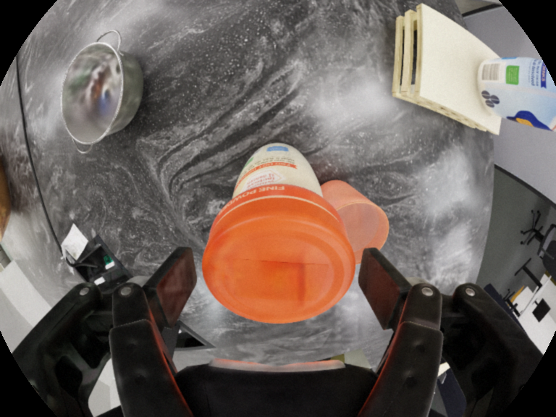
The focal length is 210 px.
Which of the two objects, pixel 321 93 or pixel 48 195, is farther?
pixel 48 195

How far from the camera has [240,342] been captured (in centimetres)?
42.8

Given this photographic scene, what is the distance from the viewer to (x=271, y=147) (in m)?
0.19

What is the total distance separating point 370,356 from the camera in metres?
0.50

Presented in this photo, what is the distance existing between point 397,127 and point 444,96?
7.6cm

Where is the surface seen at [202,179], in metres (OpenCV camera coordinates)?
(-0.094, -0.036, 0.247)

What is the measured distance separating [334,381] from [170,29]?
12.20 inches

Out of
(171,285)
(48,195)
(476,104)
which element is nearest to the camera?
(171,285)

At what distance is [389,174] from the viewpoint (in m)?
0.24

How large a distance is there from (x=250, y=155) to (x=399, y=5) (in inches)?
11.13

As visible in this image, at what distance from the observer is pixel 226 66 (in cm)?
18.7

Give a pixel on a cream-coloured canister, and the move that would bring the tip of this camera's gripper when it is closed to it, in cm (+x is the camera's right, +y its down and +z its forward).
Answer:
[292, 181], offset (0.9, -4.1, 1.0)

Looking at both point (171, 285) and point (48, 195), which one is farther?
point (48, 195)

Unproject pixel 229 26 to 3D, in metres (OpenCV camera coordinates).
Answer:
(-0.054, -0.200, 0.164)

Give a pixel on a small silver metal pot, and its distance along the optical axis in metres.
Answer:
[94,114], 0.193 metres

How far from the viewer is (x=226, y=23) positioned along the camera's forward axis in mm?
162

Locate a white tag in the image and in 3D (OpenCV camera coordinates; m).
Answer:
[77, 242], at (-0.418, 0.072, 0.288)

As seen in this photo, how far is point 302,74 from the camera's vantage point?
0.19m

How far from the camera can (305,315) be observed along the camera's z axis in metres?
0.10

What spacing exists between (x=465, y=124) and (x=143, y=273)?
59.9 cm
